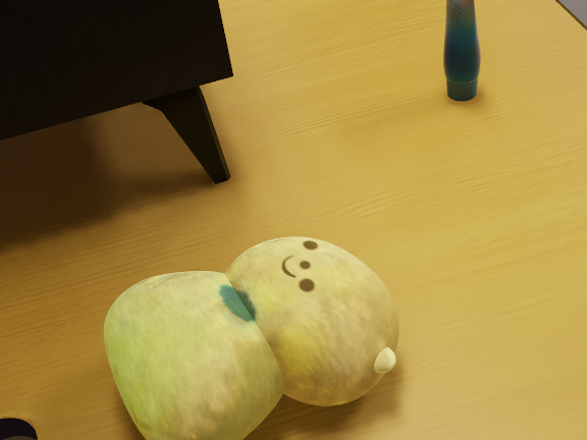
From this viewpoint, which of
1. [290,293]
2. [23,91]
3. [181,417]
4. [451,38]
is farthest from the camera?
[451,38]

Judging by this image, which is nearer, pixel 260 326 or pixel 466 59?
pixel 260 326

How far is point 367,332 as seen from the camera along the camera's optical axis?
0.605 meters

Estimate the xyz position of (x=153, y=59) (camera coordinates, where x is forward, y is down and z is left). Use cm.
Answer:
(73.8, -13.1, 11.4)

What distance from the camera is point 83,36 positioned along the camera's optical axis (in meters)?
0.707

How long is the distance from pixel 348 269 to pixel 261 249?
0.064m

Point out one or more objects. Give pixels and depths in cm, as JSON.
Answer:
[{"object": "yellow plush toy", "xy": [219, 330], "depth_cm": 59.0}]

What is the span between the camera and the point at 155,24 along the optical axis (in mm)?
719

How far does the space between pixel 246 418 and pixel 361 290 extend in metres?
0.116

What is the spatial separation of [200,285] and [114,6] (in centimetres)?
23.6

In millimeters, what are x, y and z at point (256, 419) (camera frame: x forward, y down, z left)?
(598, 133, 25)

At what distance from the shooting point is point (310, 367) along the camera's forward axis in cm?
59.2

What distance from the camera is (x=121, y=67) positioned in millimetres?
734

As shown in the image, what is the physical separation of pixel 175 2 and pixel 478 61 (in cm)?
31.8

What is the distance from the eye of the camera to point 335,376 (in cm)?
59.5

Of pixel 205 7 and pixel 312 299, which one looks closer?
pixel 312 299

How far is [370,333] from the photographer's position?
606mm

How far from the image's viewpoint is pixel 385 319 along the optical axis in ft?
2.029
